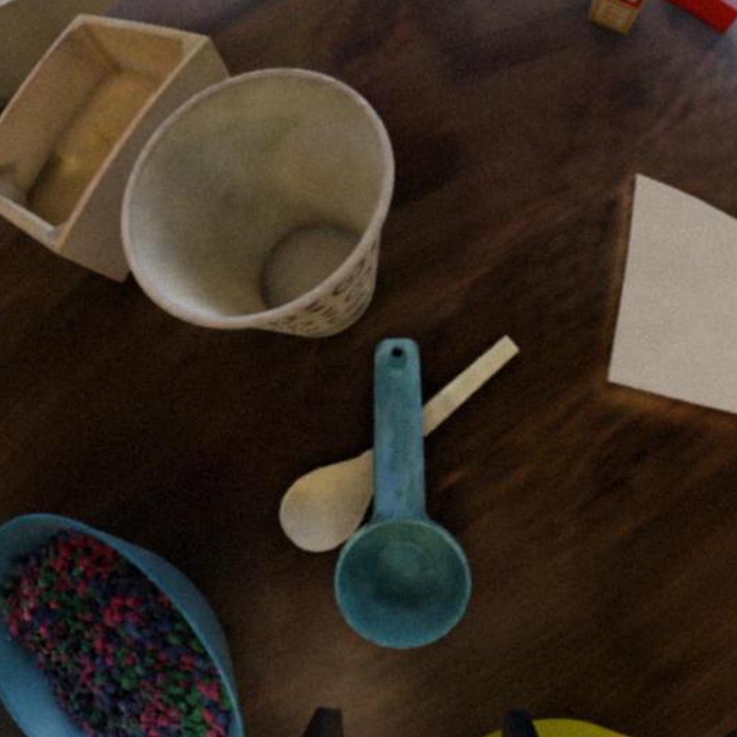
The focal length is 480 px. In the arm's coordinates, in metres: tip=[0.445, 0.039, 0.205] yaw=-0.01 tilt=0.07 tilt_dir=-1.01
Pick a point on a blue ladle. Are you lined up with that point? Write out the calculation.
Blue ladle: at (407, 559)
Spot straight below the gripper: (418, 588)
Offset right in the image ≈ -0.004 m
Offset up in the image ≈ 0.015 m
Image right, in the arm's axes = (cos(yaw), sin(yaw)) = (cos(-0.01), sin(-0.01)) = (1.000, -0.010)
Image up, in the arm's axes = (-sin(yaw), cos(yaw)) = (0.010, 1.000)
Move = offset right × image right + offset up × image up = -0.004 × (1.000, -0.010) + 0.015 × (0.010, 1.000) = (-0.004, 0.015) m
Goal = tip + move = (0.445, 0.039) + (-0.004, 0.015) = (0.441, 0.054) m
Length of the move = √((-0.004)² + 0.015²) = 0.016 m
Lined up (within 0.02 m)? 0.016 < 0.02, so yes
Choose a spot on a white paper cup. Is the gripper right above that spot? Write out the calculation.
White paper cup: at (207, 193)
Spot straight below the gripper: (418, 588)
Offset right in the image ≈ -0.082 m
Offset up in the image ≈ 0.173 m
Image right, in the arm's axes = (cos(yaw), sin(yaw)) = (cos(-0.01), sin(-0.01)) = (1.000, -0.010)
Image up, in the arm's axes = (-sin(yaw), cos(yaw)) = (0.010, 1.000)
Move = offset right × image right + offset up × image up = -0.082 × (1.000, -0.010) + 0.173 × (0.010, 1.000) = (-0.080, 0.174) m
Goal = tip + move = (0.445, 0.039) + (-0.080, 0.174) = (0.365, 0.213) m
Length of the move = √((-0.080)² + 0.174²) = 0.192 m
Lined up (within 0.02 m)? 0.192 ≥ 0.02, so no
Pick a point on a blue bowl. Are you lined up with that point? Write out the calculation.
Blue bowl: at (32, 687)
Spot straight below the gripper: (418, 588)
Offset right in the image ≈ -0.232 m
Offset up in the image ≈ -0.076 m
Image right, in the arm's axes = (cos(yaw), sin(yaw)) = (cos(-0.01), sin(-0.01)) = (1.000, -0.010)
Image up, in the arm's axes = (-sin(yaw), cos(yaw)) = (0.010, 1.000)
Move = offset right × image right + offset up × image up = -0.232 × (1.000, -0.010) + (-0.076) × (0.010, 1.000) = (-0.233, -0.074) m
Goal = tip + move = (0.445, 0.039) + (-0.233, -0.074) = (0.212, -0.035) m
Length of the move = √((-0.233)² + (-0.074)²) = 0.244 m
Lined up (within 0.02 m)? 0.244 ≥ 0.02, so no
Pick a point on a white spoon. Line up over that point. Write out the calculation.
White spoon: at (326, 507)
Spot straight below the gripper: (418, 588)
Offset right in the image ≈ -0.044 m
Offset up in the image ≈ 0.042 m
Image right, in the arm's axes = (cos(yaw), sin(yaw)) = (cos(-0.01), sin(-0.01)) = (1.000, -0.010)
Image up, in the arm's axes = (-sin(yaw), cos(yaw)) = (0.010, 1.000)
Move = offset right × image right + offset up × image up = -0.044 × (1.000, -0.010) + 0.042 × (0.010, 1.000) = (-0.044, 0.042) m
Goal = tip + move = (0.445, 0.039) + (-0.044, 0.042) = (0.401, 0.081) m
Length of the move = √((-0.044)² + 0.042²) = 0.061 m
Already lined up (within 0.02 m)? 0.061 ≥ 0.02, so no
